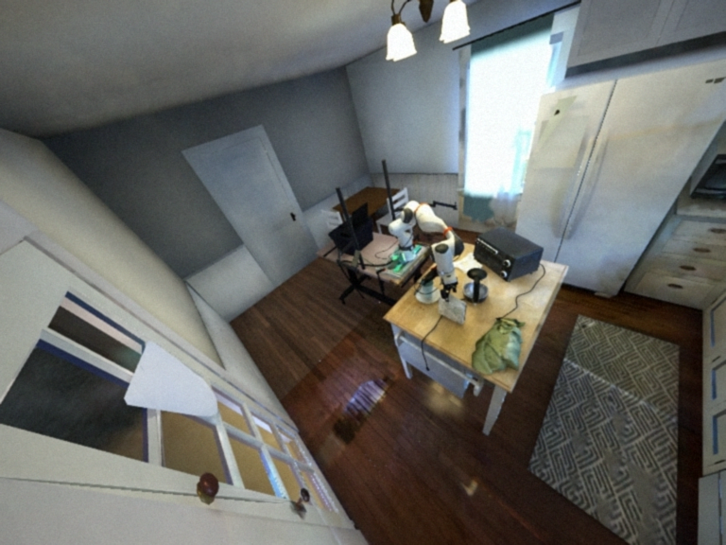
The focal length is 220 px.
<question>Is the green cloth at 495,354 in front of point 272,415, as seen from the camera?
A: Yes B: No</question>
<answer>A: Yes</answer>
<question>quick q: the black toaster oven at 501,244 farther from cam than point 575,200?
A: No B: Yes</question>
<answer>A: No</answer>
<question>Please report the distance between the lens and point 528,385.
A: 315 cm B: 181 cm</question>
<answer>B: 181 cm</answer>
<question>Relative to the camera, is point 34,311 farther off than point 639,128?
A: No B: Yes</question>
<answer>A: No</answer>
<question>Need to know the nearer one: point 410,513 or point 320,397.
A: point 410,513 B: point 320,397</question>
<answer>A: point 410,513</answer>
